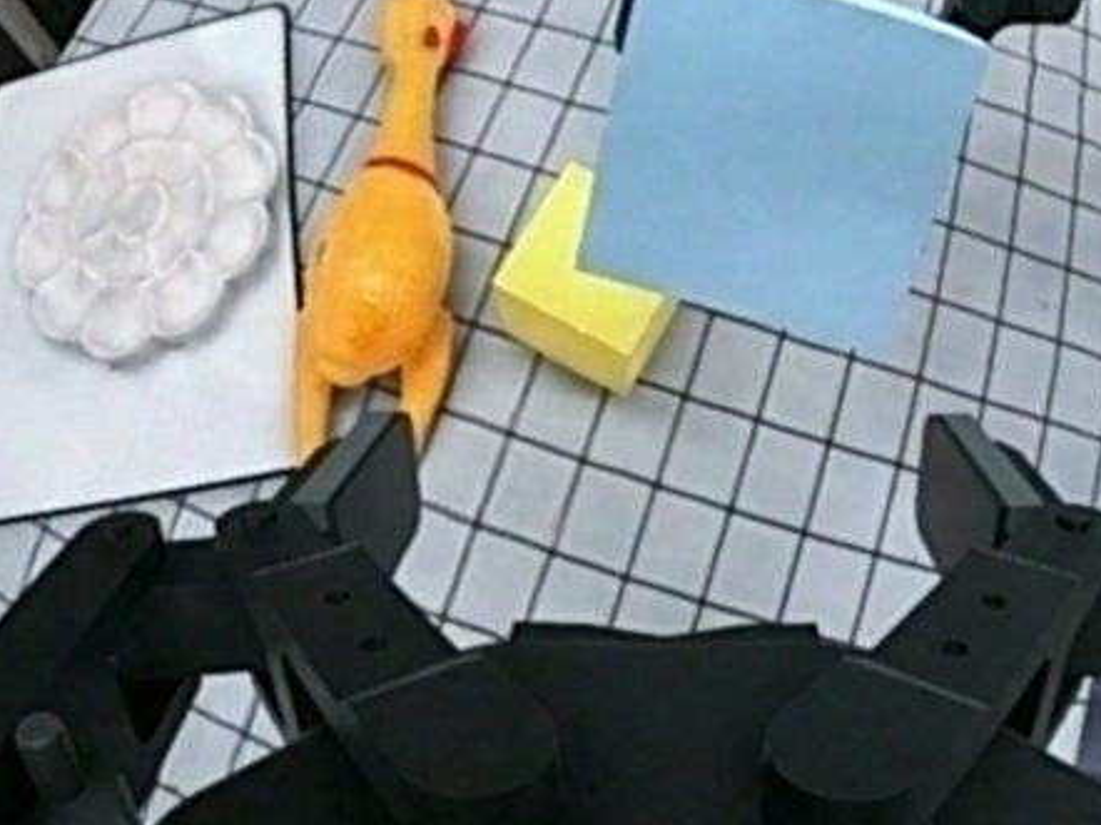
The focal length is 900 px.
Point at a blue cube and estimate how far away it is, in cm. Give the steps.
Pixel: (785, 135)
Edges: (610, 101), (941, 194)
Apparent span = √((941 - 610)² + (194 - 101)²) = 344 px
True span ≈ 7.0 cm
Distance from the camera = focal length × true span / apparent span = 900 × 7.0 / 344 = 18.3 cm
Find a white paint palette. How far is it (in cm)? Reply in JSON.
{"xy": [145, 203], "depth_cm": 46.5}
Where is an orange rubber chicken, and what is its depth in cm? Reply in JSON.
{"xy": [407, 257], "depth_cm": 41.3}
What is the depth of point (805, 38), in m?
0.170
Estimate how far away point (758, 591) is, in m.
0.428
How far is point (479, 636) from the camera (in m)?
0.409
